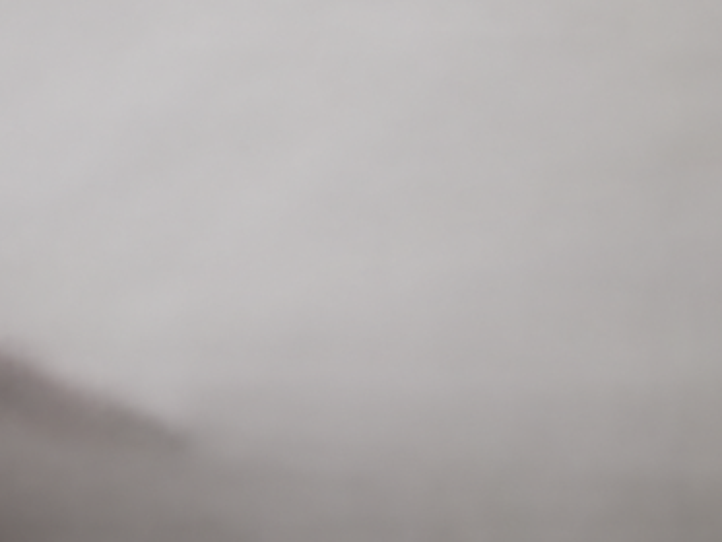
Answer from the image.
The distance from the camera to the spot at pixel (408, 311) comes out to 7.7 centimeters.
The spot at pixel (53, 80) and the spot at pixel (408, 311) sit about 2.3 centimeters from each other.
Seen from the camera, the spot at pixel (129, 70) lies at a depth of 8.0 centimeters.
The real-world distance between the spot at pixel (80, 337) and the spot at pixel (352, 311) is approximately 1.5 centimeters.
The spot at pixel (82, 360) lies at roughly 7.8 centimeters from the camera.
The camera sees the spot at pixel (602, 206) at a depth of 7.7 centimeters.
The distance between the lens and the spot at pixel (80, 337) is 7.8 centimeters.
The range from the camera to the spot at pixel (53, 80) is 8.1 centimeters.
